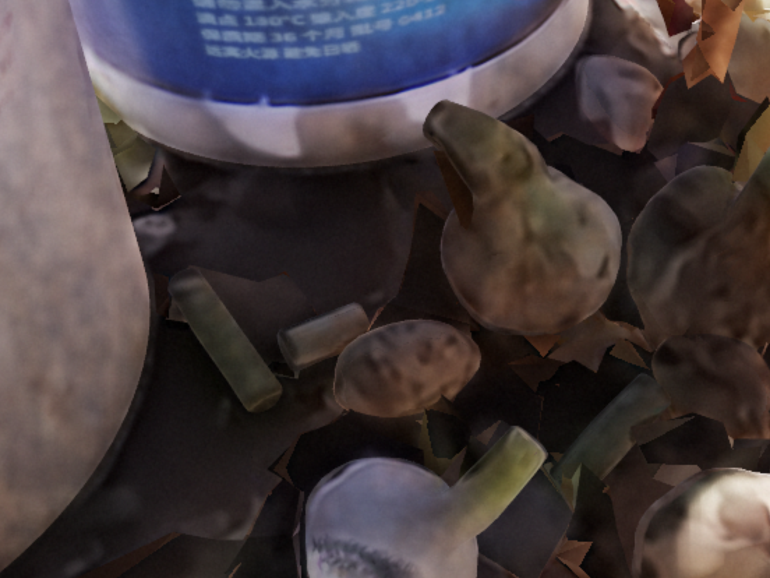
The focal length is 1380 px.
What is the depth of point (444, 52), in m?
0.537
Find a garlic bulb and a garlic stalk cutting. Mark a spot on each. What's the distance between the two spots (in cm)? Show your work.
Garlic bulb: pixel (511, 263), depth ≈ 47.9 cm
Garlic stalk cutting: pixel (230, 341), depth ≈ 49.2 cm
Difference in the image plane ≈ 10.4 cm
Depth difference = 49.2 - 47.9 = 1.3 cm
Distance = sqrt(difference in the image plane^2 + depth difference^2) = sqrt(10.4^2 + 1.3^2) = 10.5 cm
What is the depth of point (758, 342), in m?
0.481
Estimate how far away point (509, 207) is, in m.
0.471
